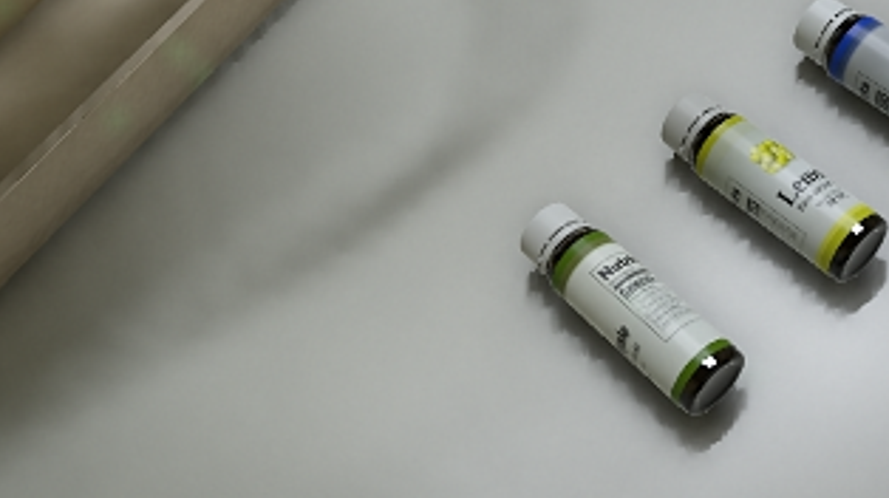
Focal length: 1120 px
What is the real-world size of the white bottle near (796, 185) at its longest? Report lengths in cm. No need to be exact.
7 cm, roughly.
What's the actual width across the white bottle near (796, 185)? Report lengths in cm. No need to be exact.
It measures about 2 cm.
How far is the white bottle near (796, 185) from where the picture was taken? Report lengths in cm. No need to be exact.
It's 34 cm away.
